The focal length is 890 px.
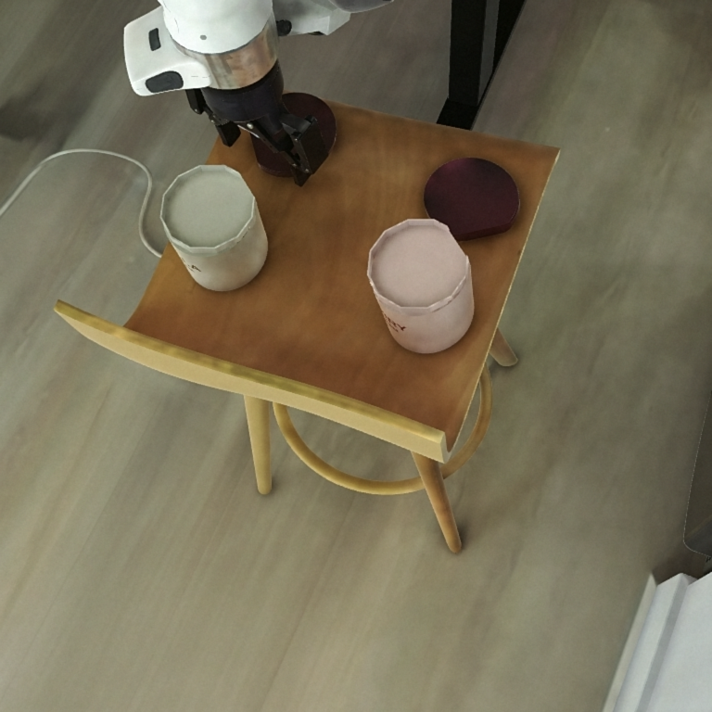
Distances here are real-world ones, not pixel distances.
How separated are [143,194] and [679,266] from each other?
3.167ft

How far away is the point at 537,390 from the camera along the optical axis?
1.44 metres

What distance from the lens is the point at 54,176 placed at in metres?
1.70

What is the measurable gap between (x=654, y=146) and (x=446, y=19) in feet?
1.58

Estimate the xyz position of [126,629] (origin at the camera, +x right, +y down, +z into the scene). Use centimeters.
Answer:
(-35.1, 41.9, 136.5)

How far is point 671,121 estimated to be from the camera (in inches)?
63.20

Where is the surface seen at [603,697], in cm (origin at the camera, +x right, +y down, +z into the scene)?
(34.9, 48.3, 126.2)

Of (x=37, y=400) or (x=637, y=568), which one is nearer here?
(x=637, y=568)

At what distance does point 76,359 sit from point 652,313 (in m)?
0.98

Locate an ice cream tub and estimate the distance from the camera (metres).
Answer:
(199, 232), 0.820 metres

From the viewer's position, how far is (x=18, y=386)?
1.54 m

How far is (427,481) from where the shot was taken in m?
1.13

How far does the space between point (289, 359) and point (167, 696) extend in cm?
71.8

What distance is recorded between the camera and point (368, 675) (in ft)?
4.28

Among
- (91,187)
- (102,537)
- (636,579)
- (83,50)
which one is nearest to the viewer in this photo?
(636,579)

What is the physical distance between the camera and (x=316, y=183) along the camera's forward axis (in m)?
0.92

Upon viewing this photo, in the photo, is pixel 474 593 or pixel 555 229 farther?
pixel 555 229

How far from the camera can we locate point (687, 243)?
1512 millimetres
